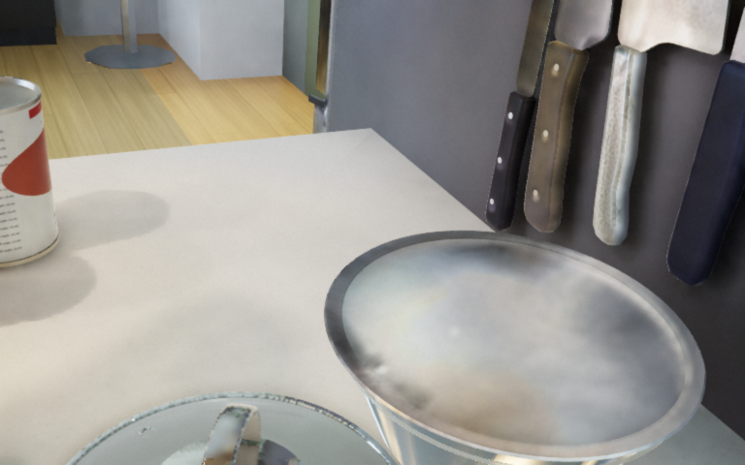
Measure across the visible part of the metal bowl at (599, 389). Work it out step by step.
Actual span ≈ 18.4 cm
Edge pixels: (325, 298), (704, 393)
Apparent span = √((704 - 325)² + (393 - 298)²) = 391 px
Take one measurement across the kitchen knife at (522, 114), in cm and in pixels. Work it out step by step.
Actual span ≈ 2.1 cm
Edge pixels: (505, 111), (533, 116)
Apparent span = √((533 - 505)² + (116 - 111)²) = 28 px
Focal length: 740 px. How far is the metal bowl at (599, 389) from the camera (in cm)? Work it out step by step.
Depth = focal length · actual span / apparent span = 740 · 18.4 / 391 = 34.8 cm
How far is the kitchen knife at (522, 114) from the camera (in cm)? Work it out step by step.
Depth = focal length · actual span / apparent span = 740 · 2.1 / 28 = 55.5 cm
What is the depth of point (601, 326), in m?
0.356
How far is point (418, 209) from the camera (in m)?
0.644
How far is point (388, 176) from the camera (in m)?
0.699
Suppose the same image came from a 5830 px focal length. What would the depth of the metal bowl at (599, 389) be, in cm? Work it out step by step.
Depth = focal length · actual span / apparent span = 5830 · 18.4 / 391 = 274.4 cm
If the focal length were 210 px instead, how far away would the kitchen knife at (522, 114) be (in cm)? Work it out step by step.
Depth = focal length · actual span / apparent span = 210 · 2.1 / 28 = 15.8 cm
